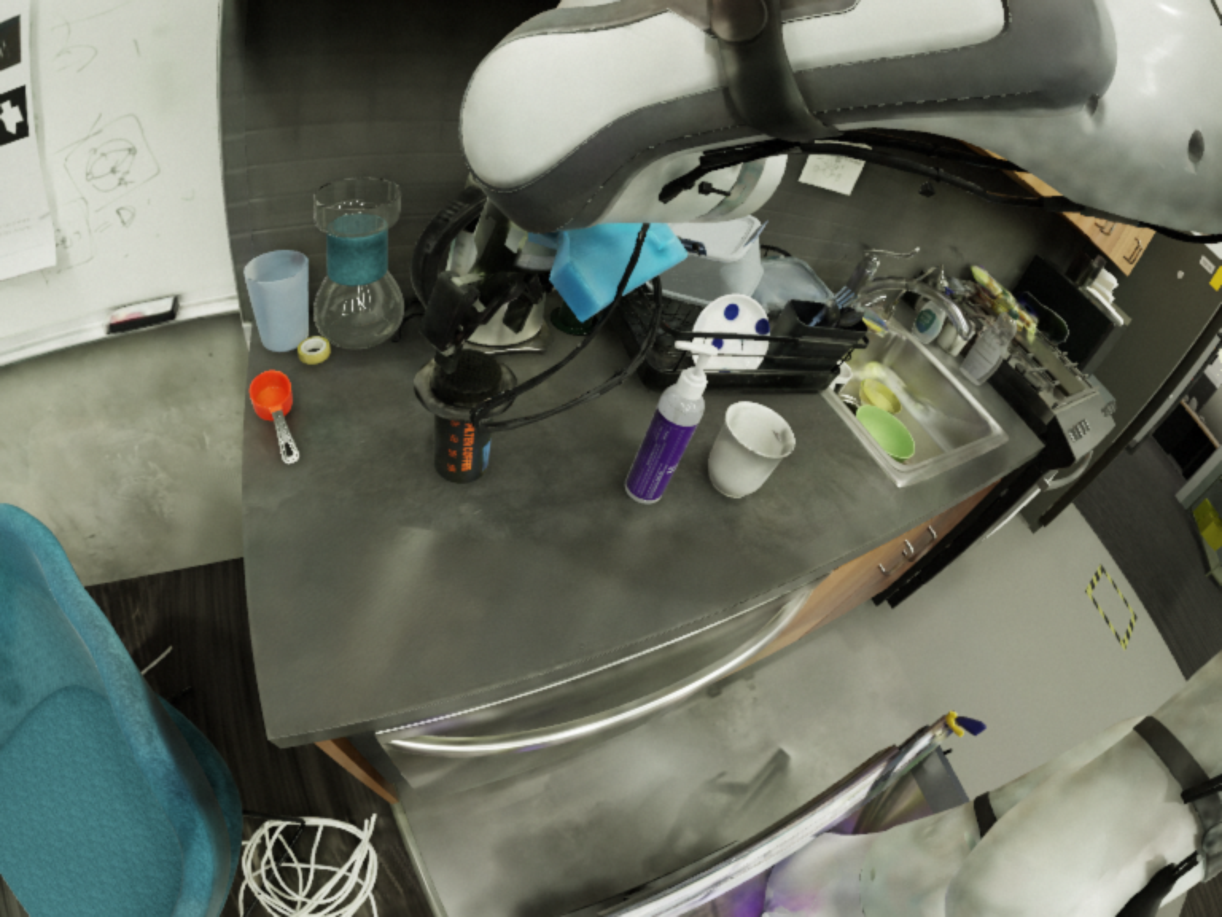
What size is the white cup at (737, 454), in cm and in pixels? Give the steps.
Real size ≈ 12.0 cm
Edges: (712, 483), (775, 412)
Size in pixels = sqrt((775 - 712)^2 + (483 - 412)^2) = 95 px
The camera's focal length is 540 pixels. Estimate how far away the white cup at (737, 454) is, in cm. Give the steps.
Distance = focal length * real size / size in pixels = 540 * 12.0 / 95 = 68.2 cm
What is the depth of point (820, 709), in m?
1.40
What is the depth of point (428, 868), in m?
0.90
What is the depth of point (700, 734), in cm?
128.2
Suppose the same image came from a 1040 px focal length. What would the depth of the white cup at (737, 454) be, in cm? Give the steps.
Distance = focal length * real size / size in pixels = 1040 * 12.0 / 95 = 131.4 cm
